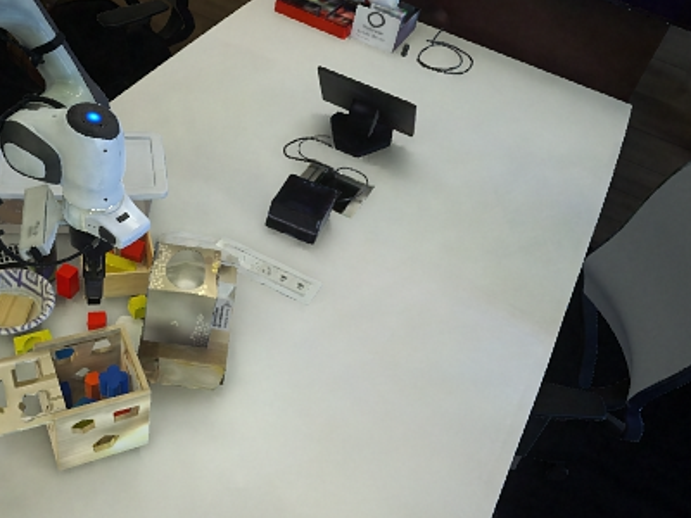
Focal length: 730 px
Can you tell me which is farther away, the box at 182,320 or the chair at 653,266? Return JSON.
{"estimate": "chair"}
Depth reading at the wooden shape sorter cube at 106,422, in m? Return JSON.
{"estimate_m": 1.06}
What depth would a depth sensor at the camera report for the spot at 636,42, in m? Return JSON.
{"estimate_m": 2.24}
